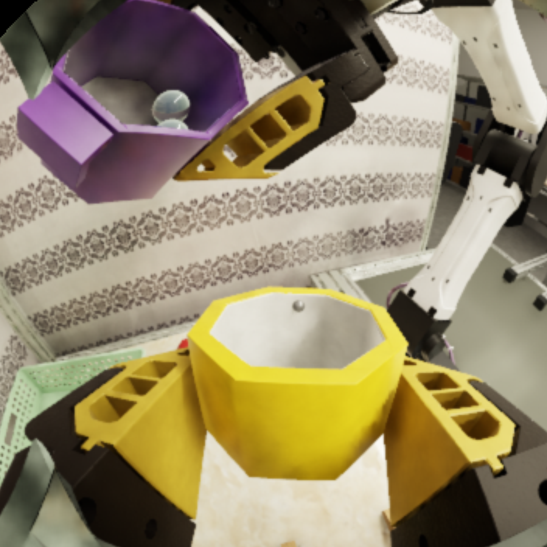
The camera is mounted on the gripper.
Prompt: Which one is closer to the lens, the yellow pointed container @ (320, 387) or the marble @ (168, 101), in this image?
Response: The yellow pointed container

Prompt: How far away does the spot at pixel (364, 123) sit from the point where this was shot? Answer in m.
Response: Around 0.474 m

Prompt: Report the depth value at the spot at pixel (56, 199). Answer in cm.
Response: Around 39.0 cm

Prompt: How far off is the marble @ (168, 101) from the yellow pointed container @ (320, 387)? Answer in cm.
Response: Around 11.0 cm

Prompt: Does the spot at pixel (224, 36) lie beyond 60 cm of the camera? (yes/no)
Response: No

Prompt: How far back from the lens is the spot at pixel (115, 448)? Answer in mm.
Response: Around 40 mm

